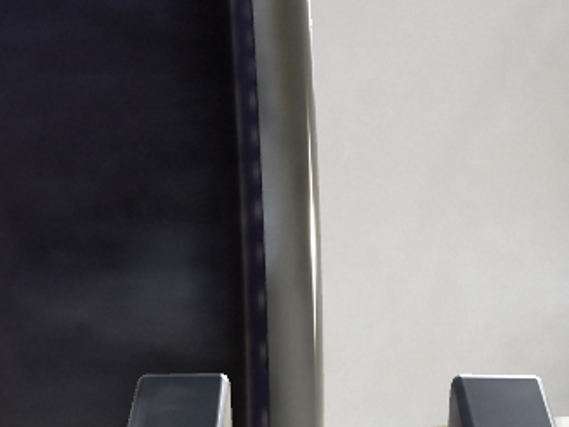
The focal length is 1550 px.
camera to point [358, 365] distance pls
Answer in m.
around 0.652 meters
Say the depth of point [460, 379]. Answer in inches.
around 4.6 inches
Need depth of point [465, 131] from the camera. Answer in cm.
around 55.2 centimeters
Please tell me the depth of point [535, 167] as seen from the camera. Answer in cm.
around 57.0 centimeters
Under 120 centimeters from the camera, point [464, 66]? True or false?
true
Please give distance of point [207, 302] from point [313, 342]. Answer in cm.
around 1.9 centimeters
